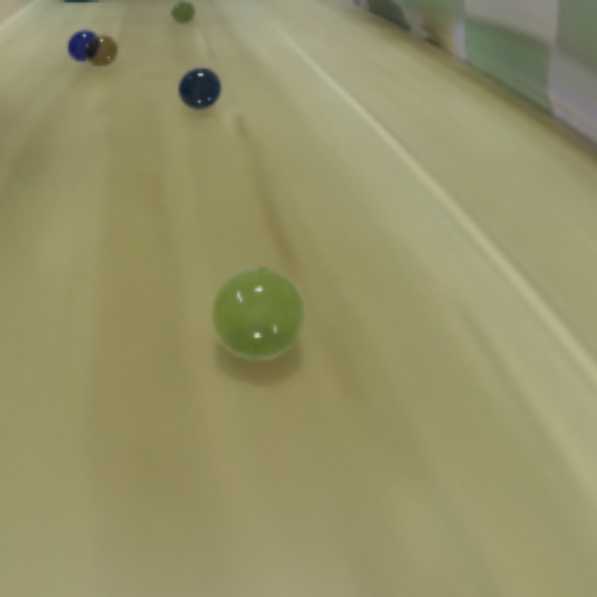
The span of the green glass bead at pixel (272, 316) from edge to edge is 1.4 centimeters.
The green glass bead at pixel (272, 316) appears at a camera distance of 8.0 centimeters.
